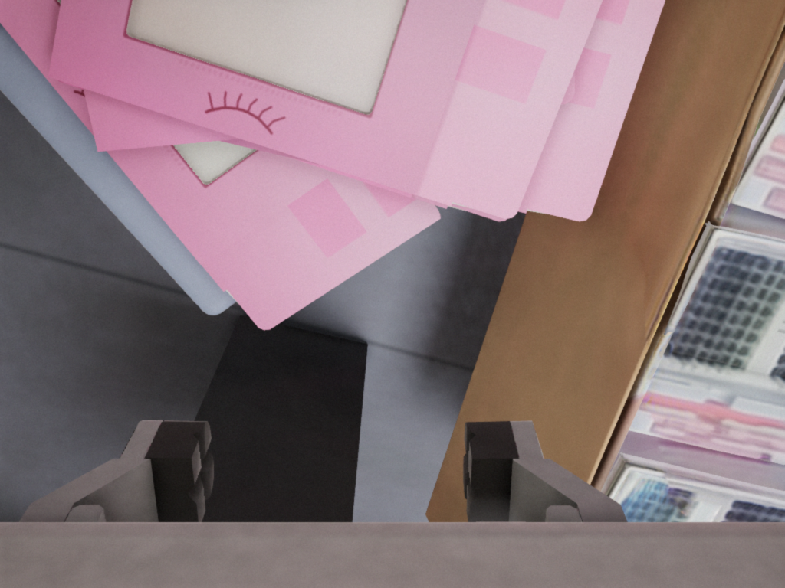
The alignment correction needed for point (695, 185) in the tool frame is 19.2 cm right and 3.1 cm down.
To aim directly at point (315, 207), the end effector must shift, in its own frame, down.
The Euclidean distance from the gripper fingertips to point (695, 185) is 38.1 cm.
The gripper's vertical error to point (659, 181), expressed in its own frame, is 3.6 cm down.
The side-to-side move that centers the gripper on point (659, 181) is 17.9 cm right.
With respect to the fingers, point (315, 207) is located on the left.
